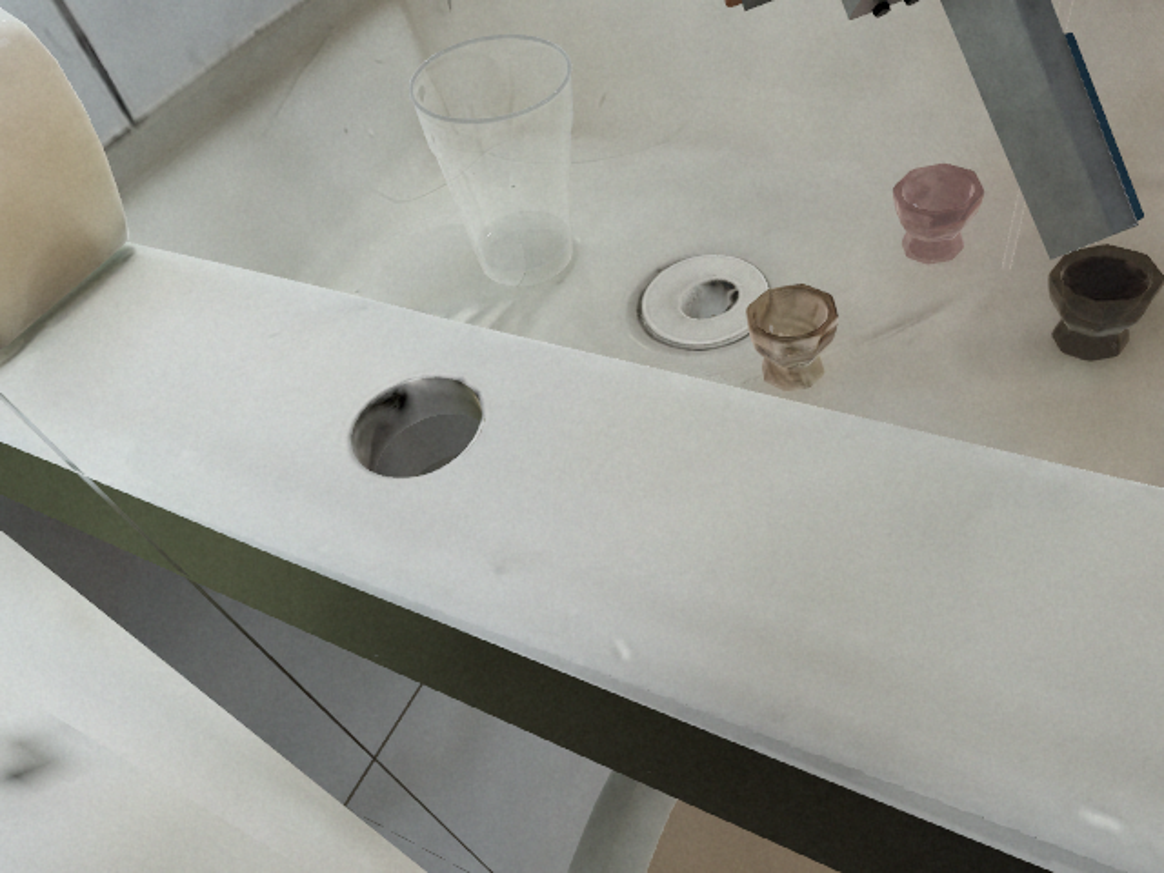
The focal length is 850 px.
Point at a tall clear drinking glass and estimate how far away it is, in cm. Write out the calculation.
Pixel: (517, 199)
Edge pixels: (491, 35), (491, 279)
Size in the image = 279 − 35 = 244 px
Actual size ≈ 11.0 cm
Depth = focal length × actual size / size in the image = 850 × 11.0 / 244 = 38.3 cm
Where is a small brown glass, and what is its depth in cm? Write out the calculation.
Pixel: (779, 315)
Edge pixels: (787, 285), (803, 385)
Size in the image = √((803 − 787)² + (385 − 285)²) = 101 px
Actual size ≈ 4.1 cm
Depth = focal length × actual size / size in the image = 850 × 4.1 / 101 = 34.5 cm
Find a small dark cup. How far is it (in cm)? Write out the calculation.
Pixel: (1086, 293)
Edge pixels: (1051, 269), (1135, 323)
Size in the image = √((1135 − 1051)² + (323 − 269)²) = 100 px
Actual size ≈ 3.4 cm
Depth = focal length × actual size / size in the image = 850 × 3.4 / 100 = 28.9 cm
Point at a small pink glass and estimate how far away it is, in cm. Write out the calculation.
Pixel: (935, 233)
Edge pixels: (932, 165), (951, 257)
Size in the image = √((951 − 932)² + (257 − 165)²) = 94 px
Actual size ≈ 4.1 cm
Depth = focal length × actual size / size in the image = 850 × 4.1 / 94 = 37.1 cm
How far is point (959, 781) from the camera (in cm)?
13.2
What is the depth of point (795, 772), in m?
0.184
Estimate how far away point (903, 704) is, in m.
0.143
